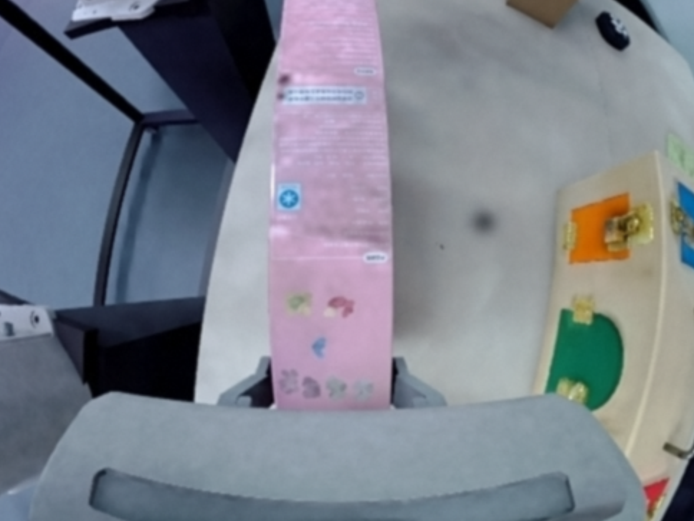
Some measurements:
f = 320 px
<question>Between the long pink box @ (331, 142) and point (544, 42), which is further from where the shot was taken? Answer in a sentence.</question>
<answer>Point (544, 42) lies farther out.</answer>
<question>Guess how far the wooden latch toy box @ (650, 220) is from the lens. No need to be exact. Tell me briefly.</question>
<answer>Maybe 0.15 m.</answer>
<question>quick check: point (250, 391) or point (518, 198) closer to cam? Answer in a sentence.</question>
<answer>That would be point (250, 391).</answer>
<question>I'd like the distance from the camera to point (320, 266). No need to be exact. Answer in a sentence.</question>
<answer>It's about 0.13 m away.</answer>
